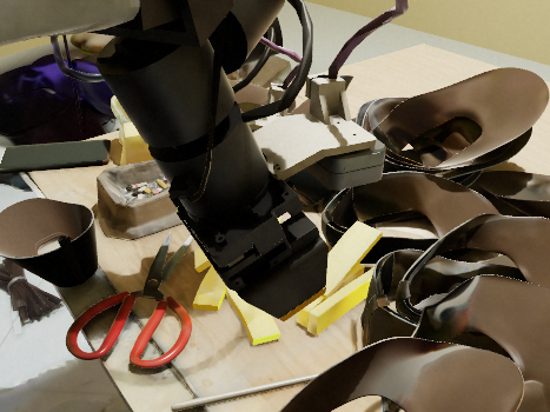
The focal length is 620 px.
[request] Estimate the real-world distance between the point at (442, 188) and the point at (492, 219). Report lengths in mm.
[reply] 144 mm
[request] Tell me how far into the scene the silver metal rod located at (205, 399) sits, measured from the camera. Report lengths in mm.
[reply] 567 mm
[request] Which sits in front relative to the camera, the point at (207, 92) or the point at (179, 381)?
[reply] the point at (207, 92)
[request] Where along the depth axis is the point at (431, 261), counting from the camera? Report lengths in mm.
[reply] 683 mm
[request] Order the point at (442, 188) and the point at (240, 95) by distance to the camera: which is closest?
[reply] the point at (442, 188)
